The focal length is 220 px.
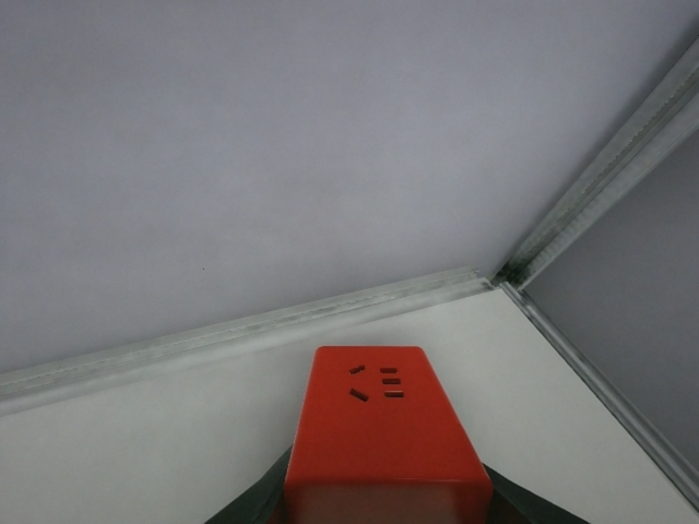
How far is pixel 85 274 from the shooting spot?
13.7 centimetres

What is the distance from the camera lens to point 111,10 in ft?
0.232

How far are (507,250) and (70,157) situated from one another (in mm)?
350

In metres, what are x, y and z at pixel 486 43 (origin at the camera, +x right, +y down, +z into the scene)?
(0.065, -0.104, 0.103)

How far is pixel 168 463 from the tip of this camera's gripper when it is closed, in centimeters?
11.9

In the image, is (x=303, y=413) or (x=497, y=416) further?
(x=497, y=416)

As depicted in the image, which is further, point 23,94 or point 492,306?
point 492,306

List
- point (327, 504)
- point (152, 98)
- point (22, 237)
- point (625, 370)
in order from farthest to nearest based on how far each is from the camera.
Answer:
point (625, 370) > point (22, 237) > point (152, 98) > point (327, 504)

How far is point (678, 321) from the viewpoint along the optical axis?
15.5 cm

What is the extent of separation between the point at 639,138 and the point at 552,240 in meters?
0.087

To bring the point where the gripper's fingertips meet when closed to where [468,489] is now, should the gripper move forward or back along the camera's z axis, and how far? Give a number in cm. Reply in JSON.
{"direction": "back", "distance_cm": 4.0}

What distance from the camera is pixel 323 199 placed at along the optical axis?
5.61 inches

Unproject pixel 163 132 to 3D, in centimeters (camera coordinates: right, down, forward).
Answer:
(-8.3, -5.7, 9.7)

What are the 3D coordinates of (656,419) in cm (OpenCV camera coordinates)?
(24.8, 12.7, 17.5)

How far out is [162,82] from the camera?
0.280 ft

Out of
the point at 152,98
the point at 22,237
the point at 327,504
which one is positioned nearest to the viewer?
the point at 327,504

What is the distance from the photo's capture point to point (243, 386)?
0.147 metres

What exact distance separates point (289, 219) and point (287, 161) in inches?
1.55

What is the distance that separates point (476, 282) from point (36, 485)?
34.0cm

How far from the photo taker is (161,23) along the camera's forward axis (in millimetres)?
75

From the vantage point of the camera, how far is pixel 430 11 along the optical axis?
3.56 inches

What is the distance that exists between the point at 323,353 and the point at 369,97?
0.129 metres

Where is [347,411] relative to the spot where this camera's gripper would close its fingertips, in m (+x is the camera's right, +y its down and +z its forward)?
(-0.012, -0.025, -0.021)

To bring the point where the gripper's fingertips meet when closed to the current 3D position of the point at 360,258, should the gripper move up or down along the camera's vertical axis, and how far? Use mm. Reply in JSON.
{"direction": "up", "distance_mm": 83}

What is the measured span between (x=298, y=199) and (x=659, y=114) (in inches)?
9.35

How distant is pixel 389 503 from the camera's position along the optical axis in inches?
2.42
